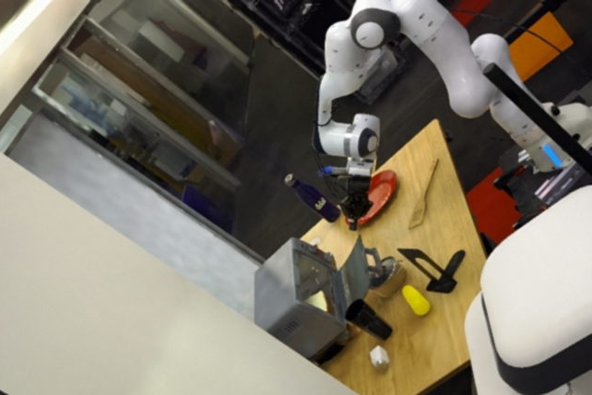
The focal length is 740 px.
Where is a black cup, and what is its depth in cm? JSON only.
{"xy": [371, 324], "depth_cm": 211.3}
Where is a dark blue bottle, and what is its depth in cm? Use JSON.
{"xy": [322, 206], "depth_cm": 286.6}
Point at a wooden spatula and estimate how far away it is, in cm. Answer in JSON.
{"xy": [418, 219], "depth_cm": 239.3}
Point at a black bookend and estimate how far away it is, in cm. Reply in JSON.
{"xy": [440, 285], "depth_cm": 208.5}
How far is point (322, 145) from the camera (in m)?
2.195
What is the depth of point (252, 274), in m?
2.828
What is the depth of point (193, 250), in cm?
266.4
